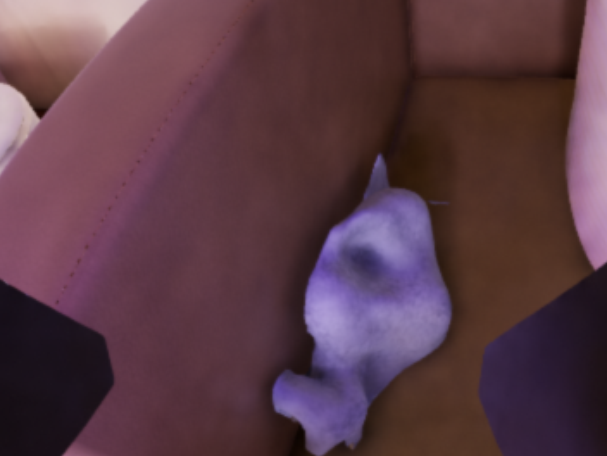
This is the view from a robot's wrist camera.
how far should the hand go to the side and up or down to be in front of the spot at pixel x=102, y=410
(in centimetres) Aligning the claw with the spot at pixel x=102, y=410 in the gripper's frame takes 7.8 centimetres left and 6.2 centimetres down.
How far is the fingertip position from the crumpled blue rag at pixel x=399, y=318 in centimetres? The crumpled blue rag sits 24.5 centimetres from the gripper's fingertips.
Fingertips: closer than 31 centimetres to the spot at pixel x=256, y=234? Yep
please estimate depth for the spot at pixel x=102, y=410
(in centimetres) From the lens, the spot at pixel x=102, y=410 is about 14.8 centimetres away.
